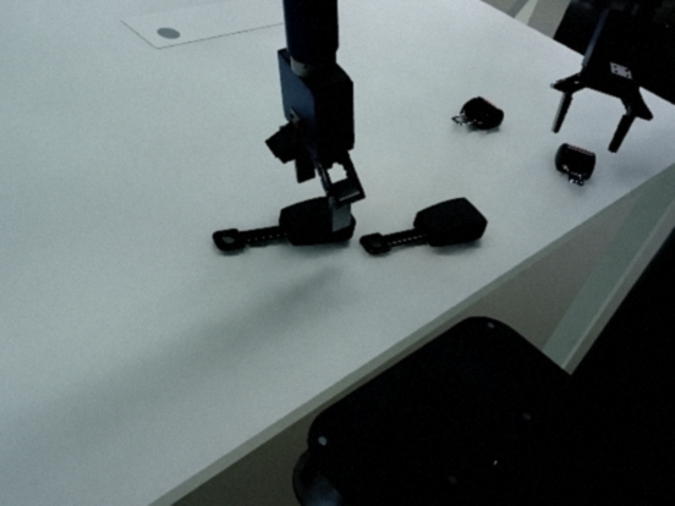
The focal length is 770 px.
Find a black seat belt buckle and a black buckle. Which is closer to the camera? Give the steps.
Black seat belt buckle: at (301, 231), depth ≈ 82.9 cm
Black buckle: at (580, 164), depth ≈ 108.1 cm
Depths: 82.9 < 108.1
Closer to the camera: black seat belt buckle
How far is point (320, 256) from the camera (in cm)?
84.1
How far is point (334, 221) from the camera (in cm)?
80.1
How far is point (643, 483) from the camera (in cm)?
90.8
